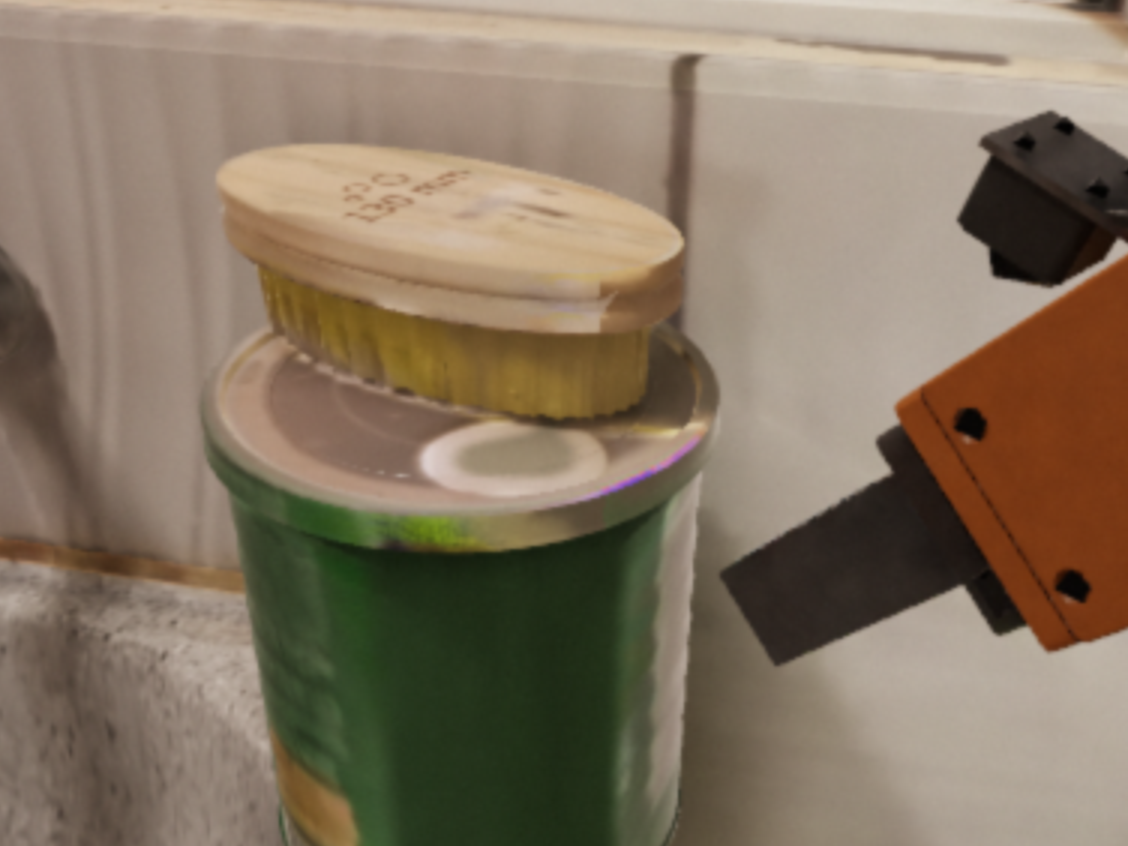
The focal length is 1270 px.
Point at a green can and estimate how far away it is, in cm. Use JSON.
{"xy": [496, 694], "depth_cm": 30.9}
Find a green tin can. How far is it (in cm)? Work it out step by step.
Pixel: (517, 481)
Edge pixels: (204, 439), (716, 435)
Size in pixels = √((716 - 204)² + (439 - 435)²) = 512 px
Real size ≈ 12.2 cm
Distance = focal length · real size / size in pixels = 1270 · 12.2 / 512 = 30.3 cm
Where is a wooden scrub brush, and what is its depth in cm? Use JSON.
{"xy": [349, 253], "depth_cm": 29.8}
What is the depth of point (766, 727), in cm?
48.7
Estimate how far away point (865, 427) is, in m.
0.411
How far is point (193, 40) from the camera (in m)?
0.386
